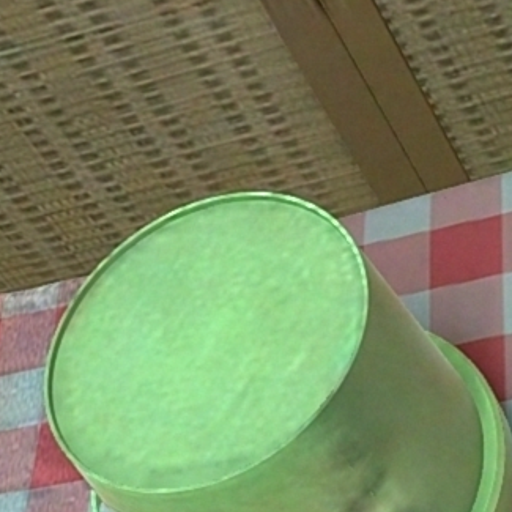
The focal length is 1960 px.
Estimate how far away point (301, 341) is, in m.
0.65
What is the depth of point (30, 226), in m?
1.35
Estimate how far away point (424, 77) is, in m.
1.21
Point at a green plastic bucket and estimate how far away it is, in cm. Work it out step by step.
Position in the image: (192, 388)
Edges: (91, 499), (432, 340)
Apparent size = √((432 − 91)² + (499 − 340)²) = 376 px
Actual size ≈ 13.0 cm
Depth = focal length × actual size / apparent size = 1960 × 13.0 / 376 = 67.8 cm
